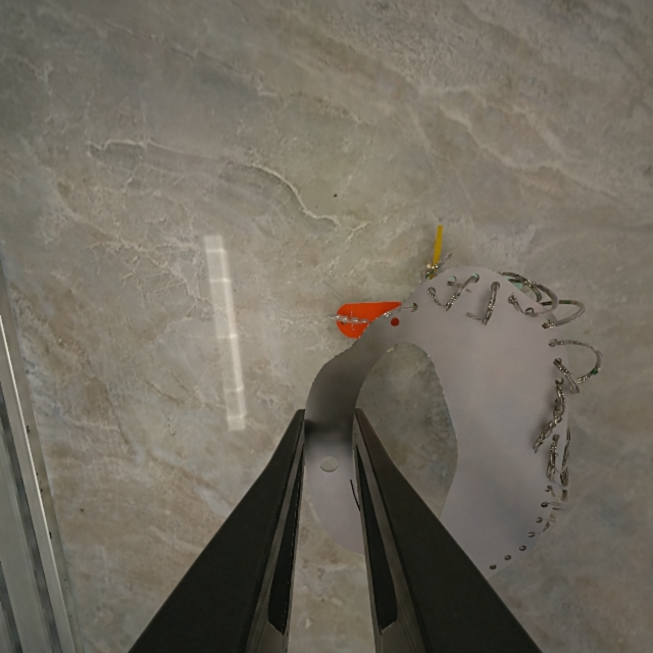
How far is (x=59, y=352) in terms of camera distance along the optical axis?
0.449 feet

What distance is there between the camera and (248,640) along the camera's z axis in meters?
0.03

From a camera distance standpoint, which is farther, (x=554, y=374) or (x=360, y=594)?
(x=360, y=594)

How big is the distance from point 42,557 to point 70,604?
4.9cm

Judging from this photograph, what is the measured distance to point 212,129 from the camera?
12.8 cm

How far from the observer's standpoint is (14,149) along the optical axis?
126 mm

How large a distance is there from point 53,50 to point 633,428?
1.603 feet

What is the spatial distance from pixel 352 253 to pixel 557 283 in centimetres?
15.4

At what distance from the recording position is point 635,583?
16.4 centimetres

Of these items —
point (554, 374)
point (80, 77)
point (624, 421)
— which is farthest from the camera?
point (624, 421)

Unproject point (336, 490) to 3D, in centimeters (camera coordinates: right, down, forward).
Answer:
(0.5, 8.1, 9.5)

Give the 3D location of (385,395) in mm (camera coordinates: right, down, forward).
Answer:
(44, 52, 146)

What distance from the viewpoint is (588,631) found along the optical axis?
167 millimetres

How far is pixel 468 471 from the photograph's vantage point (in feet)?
0.31

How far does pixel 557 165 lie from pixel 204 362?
0.29 metres

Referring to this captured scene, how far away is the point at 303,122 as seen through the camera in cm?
12.9

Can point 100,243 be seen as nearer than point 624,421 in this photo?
Yes

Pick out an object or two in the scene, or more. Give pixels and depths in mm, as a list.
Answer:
- key holder plate (495, 510): 97 mm
